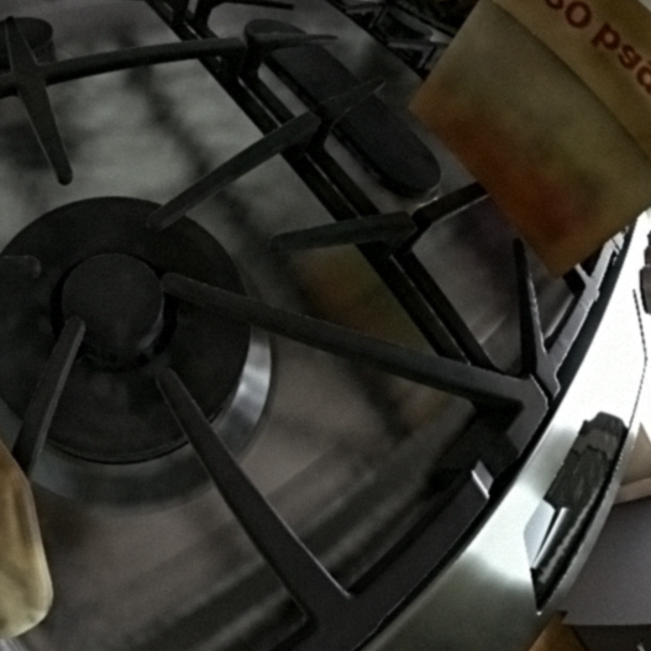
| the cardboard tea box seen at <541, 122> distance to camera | 7.0 inches |
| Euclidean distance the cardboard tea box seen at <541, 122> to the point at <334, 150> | 6.1 inches |
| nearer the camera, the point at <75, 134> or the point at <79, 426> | The point at <79, 426> |
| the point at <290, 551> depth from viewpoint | 4.2 inches |
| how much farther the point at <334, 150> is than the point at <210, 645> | 6.7 inches |
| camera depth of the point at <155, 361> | 5.8 inches |
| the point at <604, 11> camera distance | 4.8 inches |
